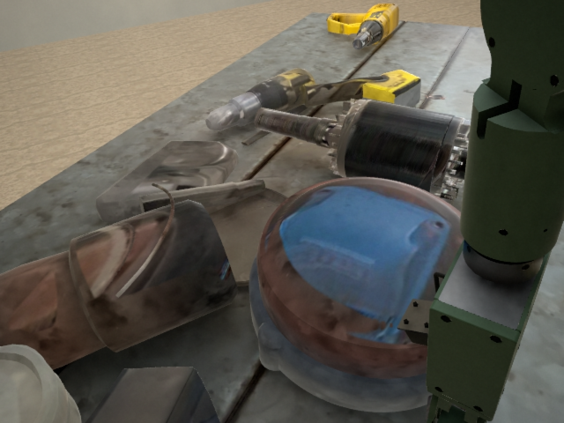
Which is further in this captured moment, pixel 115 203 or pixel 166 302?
pixel 115 203

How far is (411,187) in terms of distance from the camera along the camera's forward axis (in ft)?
1.678

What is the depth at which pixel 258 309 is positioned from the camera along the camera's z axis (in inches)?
18.18

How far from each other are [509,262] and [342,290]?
0.197 meters

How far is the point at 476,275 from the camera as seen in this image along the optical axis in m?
0.230

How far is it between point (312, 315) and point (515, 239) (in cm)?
22.8

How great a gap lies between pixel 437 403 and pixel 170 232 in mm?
276

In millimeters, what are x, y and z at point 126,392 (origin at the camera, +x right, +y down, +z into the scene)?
(-132, 153, 386)

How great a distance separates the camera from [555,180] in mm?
173

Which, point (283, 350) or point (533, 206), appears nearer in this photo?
point (533, 206)

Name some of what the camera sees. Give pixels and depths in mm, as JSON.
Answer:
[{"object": "yellow heat gun", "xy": [379, 26], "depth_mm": 1180}]

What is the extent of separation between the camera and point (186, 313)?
455mm

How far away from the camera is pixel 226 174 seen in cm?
74.5

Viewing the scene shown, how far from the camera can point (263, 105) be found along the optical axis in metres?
0.857

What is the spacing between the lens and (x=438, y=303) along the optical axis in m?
0.223

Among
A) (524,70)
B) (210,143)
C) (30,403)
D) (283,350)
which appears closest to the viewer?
(524,70)

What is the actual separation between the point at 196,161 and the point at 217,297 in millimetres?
342

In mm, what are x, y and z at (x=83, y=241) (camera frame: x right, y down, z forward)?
(-195, 29, 448)
